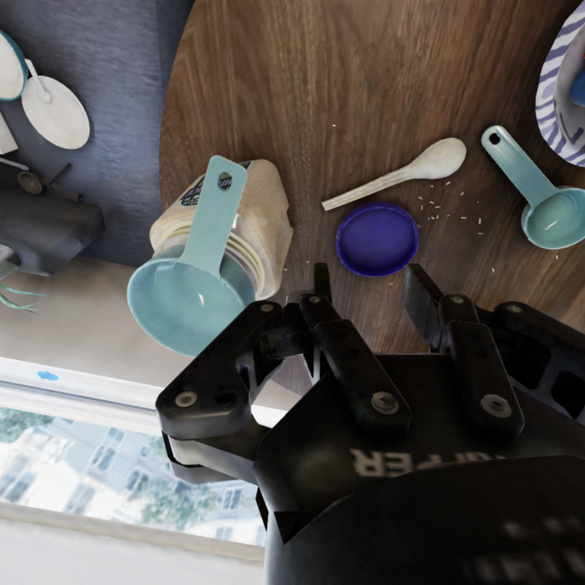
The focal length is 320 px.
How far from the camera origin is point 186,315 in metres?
0.282

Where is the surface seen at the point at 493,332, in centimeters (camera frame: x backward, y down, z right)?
(-11.7, 1.5, 7.4)

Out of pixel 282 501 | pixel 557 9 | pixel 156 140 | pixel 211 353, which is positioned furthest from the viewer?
pixel 156 140

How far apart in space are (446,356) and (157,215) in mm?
1213

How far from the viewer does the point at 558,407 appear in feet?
0.334

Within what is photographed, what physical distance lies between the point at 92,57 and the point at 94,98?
97mm

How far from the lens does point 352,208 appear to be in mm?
363

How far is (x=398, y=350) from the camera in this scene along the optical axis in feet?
1.646

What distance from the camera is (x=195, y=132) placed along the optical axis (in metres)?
0.333

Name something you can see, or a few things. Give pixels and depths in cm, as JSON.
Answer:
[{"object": "teal container", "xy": [171, 312], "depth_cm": 27.5}, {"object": "blue purple jar lid", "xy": [365, 234], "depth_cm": 37.9}, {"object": "spoon", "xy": [430, 165], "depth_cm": 31.3}, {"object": "teal measuring scoop", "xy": [569, 206], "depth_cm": 32.6}]

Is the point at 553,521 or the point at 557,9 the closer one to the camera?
the point at 553,521

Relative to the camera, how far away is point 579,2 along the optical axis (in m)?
0.239

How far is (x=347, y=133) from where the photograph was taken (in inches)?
12.43

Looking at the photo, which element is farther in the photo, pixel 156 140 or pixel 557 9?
pixel 156 140

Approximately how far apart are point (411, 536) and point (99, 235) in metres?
1.407

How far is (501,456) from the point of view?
0.218 ft

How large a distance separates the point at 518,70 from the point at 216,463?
36.3 centimetres

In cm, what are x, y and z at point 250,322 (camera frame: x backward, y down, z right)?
(-11.2, 1.0, -1.5)
